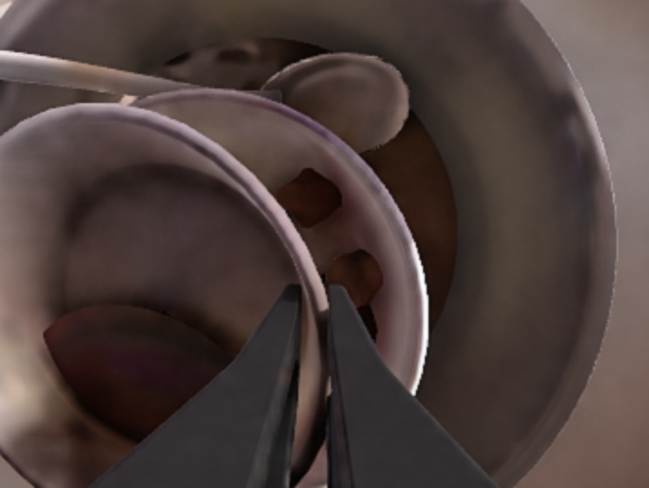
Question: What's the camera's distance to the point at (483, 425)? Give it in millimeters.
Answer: 142 mm

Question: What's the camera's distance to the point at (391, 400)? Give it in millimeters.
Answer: 66 mm

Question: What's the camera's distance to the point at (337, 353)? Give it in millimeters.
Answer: 78 mm

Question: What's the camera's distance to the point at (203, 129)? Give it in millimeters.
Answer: 165 mm

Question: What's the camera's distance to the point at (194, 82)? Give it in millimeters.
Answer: 188 mm

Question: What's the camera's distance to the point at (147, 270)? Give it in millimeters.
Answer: 146 mm

